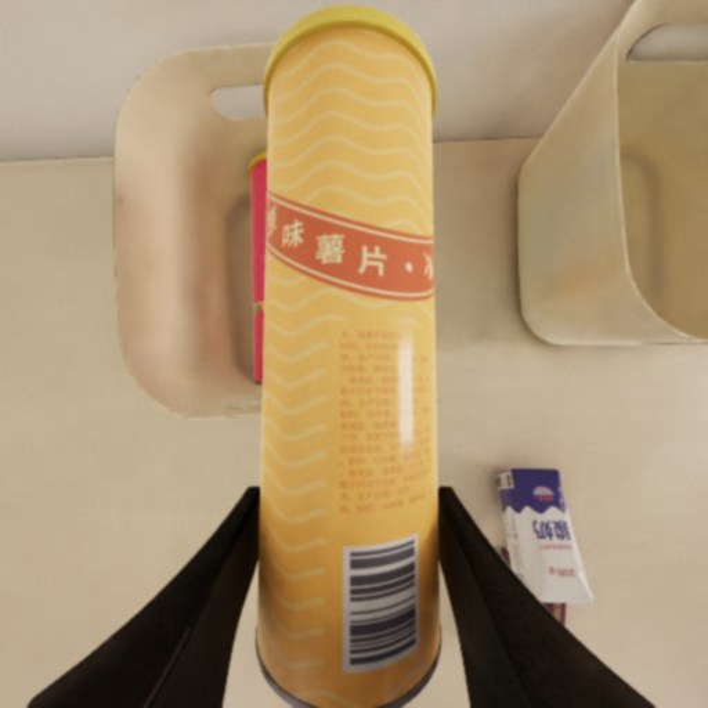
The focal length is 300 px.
The surface at (528,145) is it farther from camera than the orange yellow chip can near (360,650)? Answer yes or no.

Yes.

What is the depth value of the surface at (683,441)? (in inches) Tell me briefly.

The camera is 12.6 inches from the surface at (683,441).

Quick one: depth of the surface at (62,332)? (in inches) Tell me briefly.

Approximately 13.1 inches.

What is the distance between the surface at (271,603) and the orange yellow chip can near (360,650), measured point to point? (in inches) Tell me briefly.

About 1.1 inches, straight-line.

I wonder if the surface at (299,676) is further away from the camera than the surface at (130,701). Answer yes or no.

Yes.

